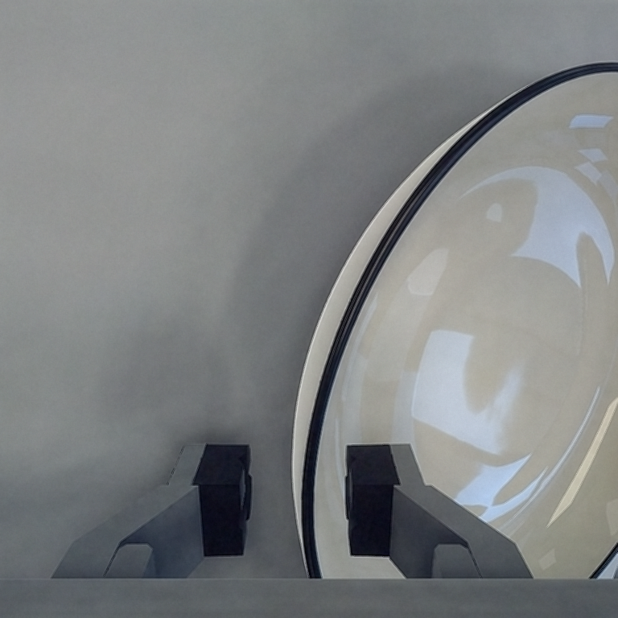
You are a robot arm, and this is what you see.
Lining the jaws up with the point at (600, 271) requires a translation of 10.8 cm right and 3.0 cm up.
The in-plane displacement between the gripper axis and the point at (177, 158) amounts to 2.5 cm left and 7.0 cm up.
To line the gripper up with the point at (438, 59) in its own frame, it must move 9.5 cm up.
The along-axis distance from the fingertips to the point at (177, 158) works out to 0.7 cm.
